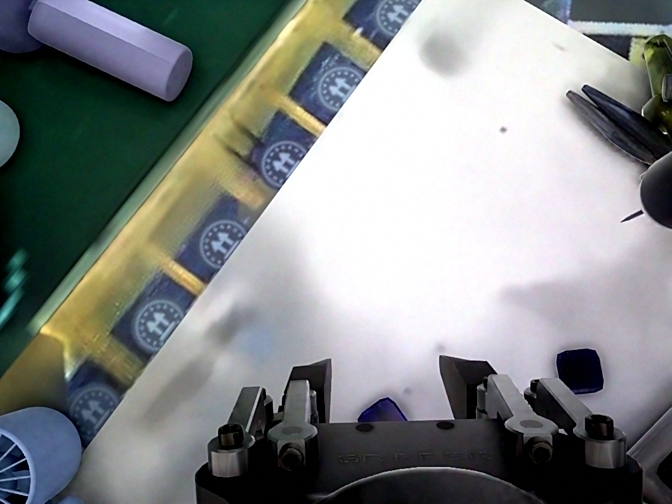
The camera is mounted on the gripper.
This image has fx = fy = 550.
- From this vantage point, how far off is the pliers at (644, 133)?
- 31.6 centimeters.
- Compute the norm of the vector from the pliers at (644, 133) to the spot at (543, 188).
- 6.3 centimeters.
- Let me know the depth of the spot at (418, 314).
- 32.1 centimeters.
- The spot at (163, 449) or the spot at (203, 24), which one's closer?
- The spot at (163, 449).
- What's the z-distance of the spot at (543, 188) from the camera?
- 33.0 centimeters.
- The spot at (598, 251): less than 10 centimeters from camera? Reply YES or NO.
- NO.
